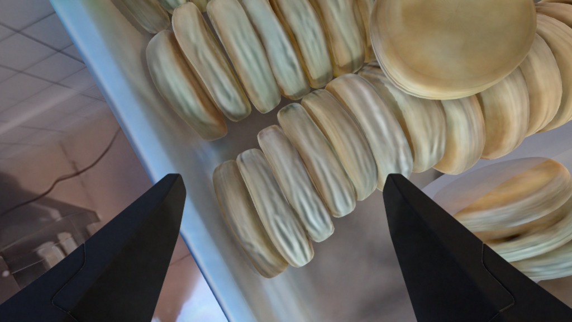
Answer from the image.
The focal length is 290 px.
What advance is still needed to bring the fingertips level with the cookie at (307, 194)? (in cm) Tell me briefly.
Something like 6.1 cm.
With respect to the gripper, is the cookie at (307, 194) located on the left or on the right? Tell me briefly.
Looks like right.
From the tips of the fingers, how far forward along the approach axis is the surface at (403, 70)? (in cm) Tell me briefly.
It's 9.6 cm.
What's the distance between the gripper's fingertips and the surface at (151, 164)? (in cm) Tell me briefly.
Distance is 11.2 cm.
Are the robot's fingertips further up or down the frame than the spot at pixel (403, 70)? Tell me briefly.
In the frame, the robot's fingertips appear further down.
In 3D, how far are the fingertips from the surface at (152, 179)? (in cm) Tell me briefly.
Approximately 11.2 cm.
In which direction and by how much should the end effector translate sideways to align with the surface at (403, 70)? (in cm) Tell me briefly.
7.2 cm to the right.
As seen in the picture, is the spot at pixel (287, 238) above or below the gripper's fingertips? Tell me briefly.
In the picture, the spot at pixel (287, 238) is below the gripper's fingertips.
